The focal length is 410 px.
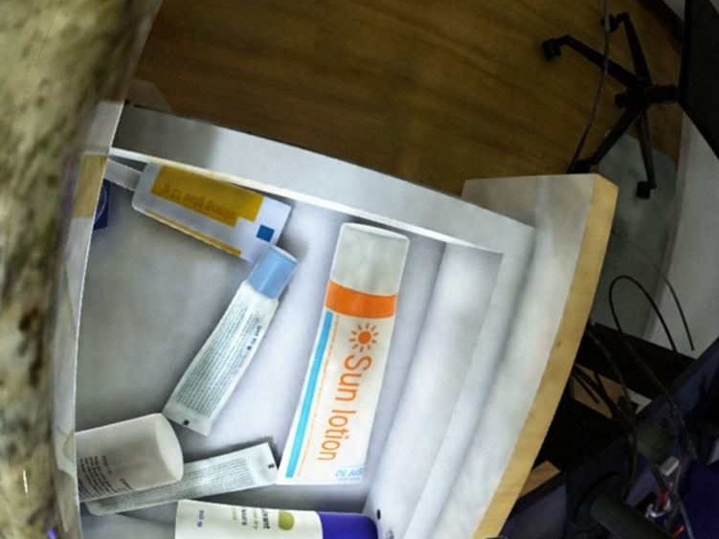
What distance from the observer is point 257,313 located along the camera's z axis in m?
0.186

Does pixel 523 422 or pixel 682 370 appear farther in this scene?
pixel 682 370

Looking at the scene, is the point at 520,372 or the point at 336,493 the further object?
the point at 336,493

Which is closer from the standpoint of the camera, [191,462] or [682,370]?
[191,462]

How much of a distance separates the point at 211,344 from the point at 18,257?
0.131 metres

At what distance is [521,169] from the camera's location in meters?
1.049

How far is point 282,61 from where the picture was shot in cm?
83.5

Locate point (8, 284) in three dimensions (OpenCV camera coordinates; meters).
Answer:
(-0.074, 0.003, 0.065)

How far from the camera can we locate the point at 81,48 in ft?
0.209

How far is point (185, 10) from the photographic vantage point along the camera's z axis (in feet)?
2.456

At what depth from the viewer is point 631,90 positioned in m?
0.988

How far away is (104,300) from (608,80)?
1478 mm

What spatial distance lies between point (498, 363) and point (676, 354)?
40.0 centimetres

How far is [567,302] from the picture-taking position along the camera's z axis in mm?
156

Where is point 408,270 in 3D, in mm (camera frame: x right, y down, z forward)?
(27, 1, 226)

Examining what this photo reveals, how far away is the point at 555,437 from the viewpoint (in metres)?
0.332

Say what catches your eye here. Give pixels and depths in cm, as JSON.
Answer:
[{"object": "office chair", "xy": [714, 102], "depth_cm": 67.5}, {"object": "white container", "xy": [117, 473], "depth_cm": 16.1}]

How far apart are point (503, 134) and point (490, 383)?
97.9 centimetres
